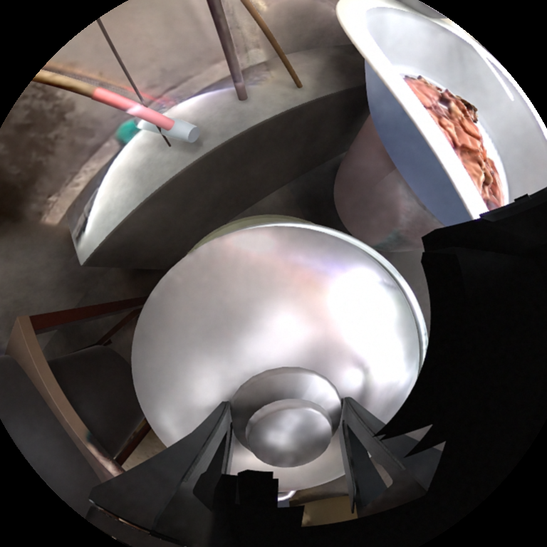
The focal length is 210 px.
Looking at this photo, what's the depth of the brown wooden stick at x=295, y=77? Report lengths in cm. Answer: Approximately 32 centimeters.
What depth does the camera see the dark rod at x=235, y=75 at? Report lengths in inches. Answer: Approximately 11 inches.
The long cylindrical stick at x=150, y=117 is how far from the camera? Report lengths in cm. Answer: Approximately 25 centimeters.
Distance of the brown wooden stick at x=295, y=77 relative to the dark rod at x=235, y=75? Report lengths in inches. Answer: Approximately 5 inches.
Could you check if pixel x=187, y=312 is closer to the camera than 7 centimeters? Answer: No.
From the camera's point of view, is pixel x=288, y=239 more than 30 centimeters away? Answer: No.
